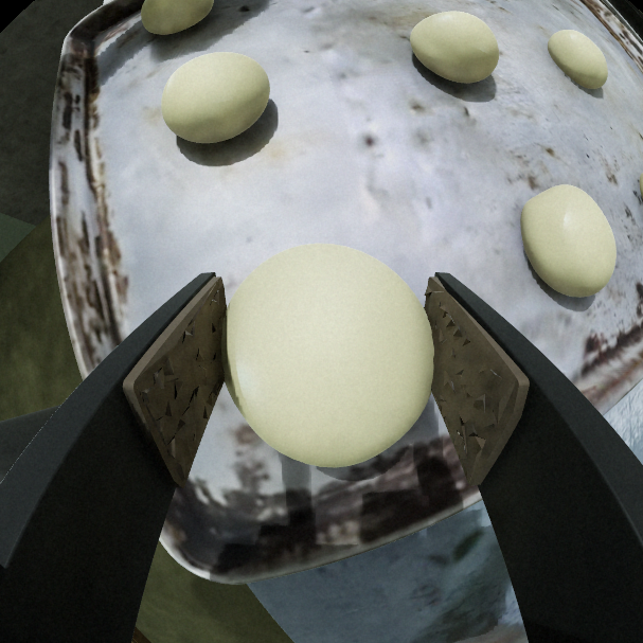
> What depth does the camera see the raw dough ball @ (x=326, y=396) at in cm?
6.0 centimetres
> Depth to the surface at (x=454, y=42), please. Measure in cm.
11.5 centimetres
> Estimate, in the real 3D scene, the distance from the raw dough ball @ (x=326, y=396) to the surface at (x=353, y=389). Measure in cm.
0.5 centimetres
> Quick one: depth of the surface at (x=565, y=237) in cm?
11.1 centimetres
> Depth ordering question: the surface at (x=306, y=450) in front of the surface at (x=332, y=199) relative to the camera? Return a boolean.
True
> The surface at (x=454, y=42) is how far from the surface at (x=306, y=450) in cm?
20.7 centimetres
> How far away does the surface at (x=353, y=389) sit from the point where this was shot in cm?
6.0 centimetres
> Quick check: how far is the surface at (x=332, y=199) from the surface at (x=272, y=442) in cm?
11.3 centimetres
